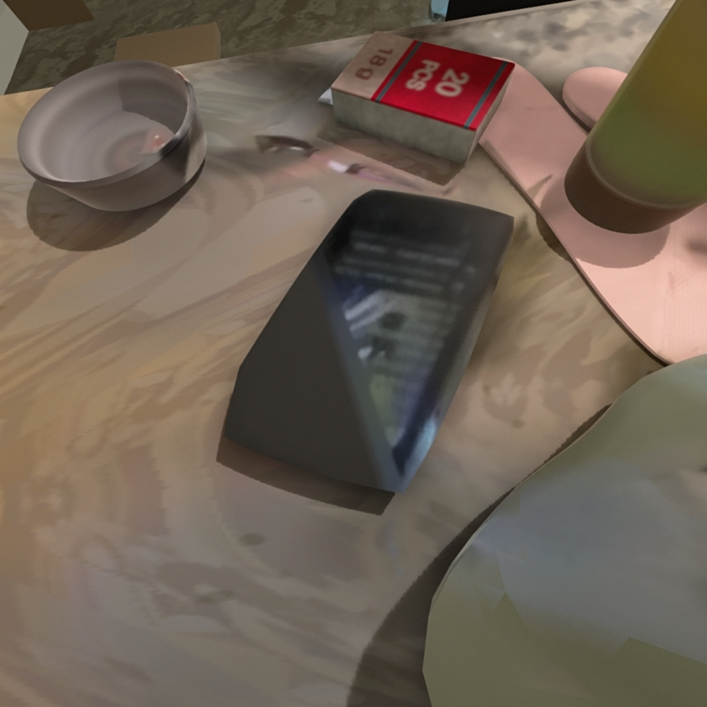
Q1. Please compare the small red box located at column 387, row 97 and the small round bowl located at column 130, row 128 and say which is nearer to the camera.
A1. small red box

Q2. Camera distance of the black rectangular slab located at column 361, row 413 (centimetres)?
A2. 10.3

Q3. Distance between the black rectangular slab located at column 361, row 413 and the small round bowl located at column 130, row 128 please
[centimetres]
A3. 23.7

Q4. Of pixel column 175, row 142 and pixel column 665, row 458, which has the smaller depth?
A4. pixel column 665, row 458

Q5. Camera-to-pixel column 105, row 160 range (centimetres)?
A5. 16.4

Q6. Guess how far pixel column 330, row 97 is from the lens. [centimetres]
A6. 17.7

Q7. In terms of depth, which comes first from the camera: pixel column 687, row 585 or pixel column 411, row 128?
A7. pixel column 687, row 585

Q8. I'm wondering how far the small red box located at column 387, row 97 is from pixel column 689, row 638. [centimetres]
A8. 22.5

